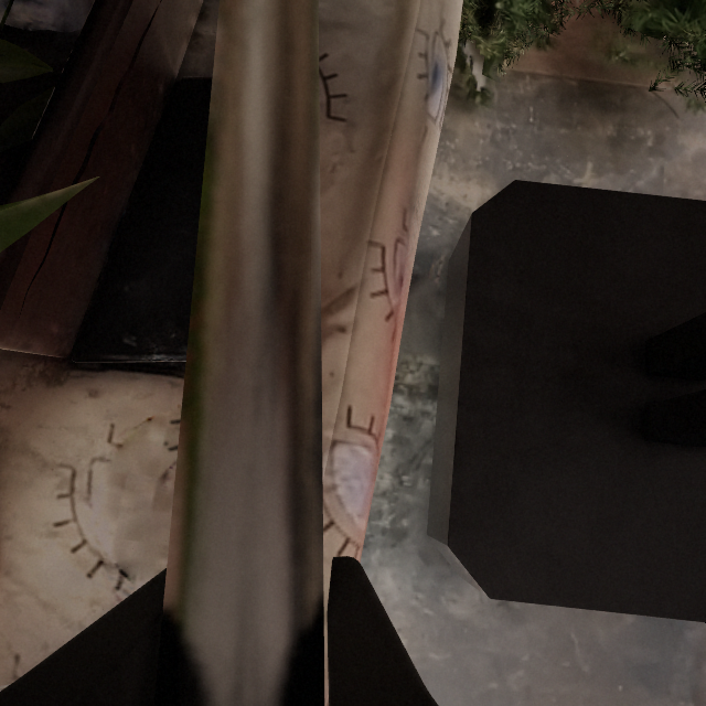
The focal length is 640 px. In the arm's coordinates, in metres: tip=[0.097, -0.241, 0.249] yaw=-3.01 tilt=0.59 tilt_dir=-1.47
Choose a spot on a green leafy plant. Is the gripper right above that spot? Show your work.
Green leafy plant: pixel (17, 212)
Spot straight below the gripper: (320, 515)
Error right in the picture ≈ -0.038 m
Error up in the picture ≈ 0.051 m
Picture right, in the arm's axes = (cos(yaw), sin(yaw)) = (cos(-3.01), sin(-3.01)) = (-0.991, -0.131)
Picture up, in the arm's axes = (-sin(yaw), cos(yaw)) = (0.131, -0.991)
Move = error right × picture right + error up × picture up = -0.038 × (-0.991, -0.131) + 0.051 × (0.131, -0.991) = (0.044, -0.046) m
Goal = tip + move = (0.097, -0.241) + (0.044, -0.046) = (0.141, -0.287) m
Distance to move = √(0.044² + (-0.046)²) = 0.064 m
Lined up (within 0.02 m)? 0.064 ≥ 0.02, so no
